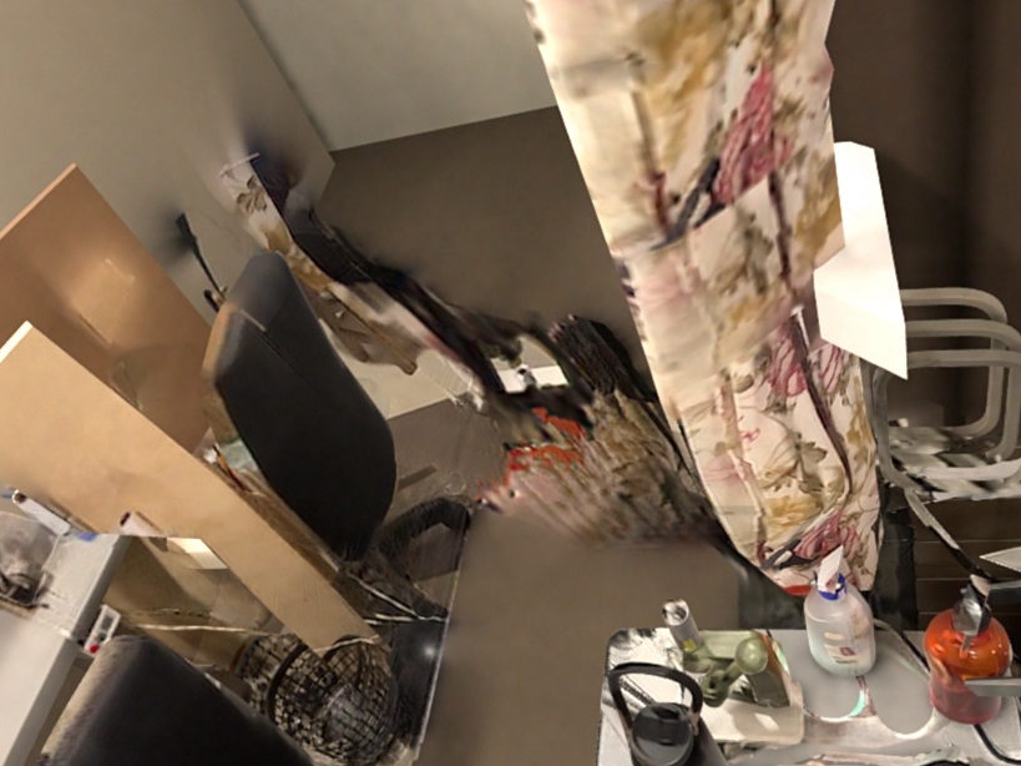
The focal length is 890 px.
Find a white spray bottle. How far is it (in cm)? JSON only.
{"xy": [833, 636], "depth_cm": 100.3}
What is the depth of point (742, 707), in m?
1.07
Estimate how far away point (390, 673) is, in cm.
188.0
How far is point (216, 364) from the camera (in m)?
1.46
